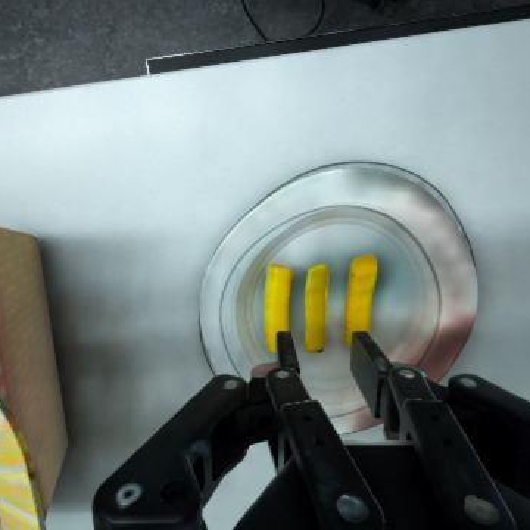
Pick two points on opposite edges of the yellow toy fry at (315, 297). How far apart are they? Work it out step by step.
Physical span ≈ 5.3 cm
Edges: (312, 353), (318, 265)
Span in the image = √((318 − 312)² + (353 − 265)²) = 88 px
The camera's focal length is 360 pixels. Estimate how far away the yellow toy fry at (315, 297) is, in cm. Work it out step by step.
Depth = focal length × physical span / span in the image = 360 × 5.3 / 88 = 21.7 cm
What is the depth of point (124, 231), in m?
0.20
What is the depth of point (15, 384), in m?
0.17
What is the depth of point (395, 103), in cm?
19.1
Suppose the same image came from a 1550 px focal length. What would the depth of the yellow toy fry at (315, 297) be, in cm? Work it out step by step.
Depth = focal length × physical span / span in the image = 1550 × 5.3 / 88 = 93.4 cm
